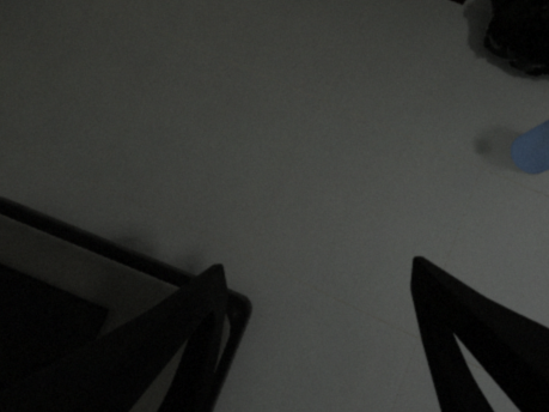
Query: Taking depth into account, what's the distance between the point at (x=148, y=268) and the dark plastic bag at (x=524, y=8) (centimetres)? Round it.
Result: Close to 75 cm.
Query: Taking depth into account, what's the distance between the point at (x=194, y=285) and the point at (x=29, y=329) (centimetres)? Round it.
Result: Close to 46 cm.
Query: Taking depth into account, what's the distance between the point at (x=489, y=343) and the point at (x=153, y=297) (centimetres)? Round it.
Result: Close to 44 cm.
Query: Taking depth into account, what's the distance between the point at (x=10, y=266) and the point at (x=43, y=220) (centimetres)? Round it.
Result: Close to 13 cm.
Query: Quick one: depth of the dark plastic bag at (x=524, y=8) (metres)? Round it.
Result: About 0.49 m.
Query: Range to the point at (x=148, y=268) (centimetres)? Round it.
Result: Its depth is about 55 cm.
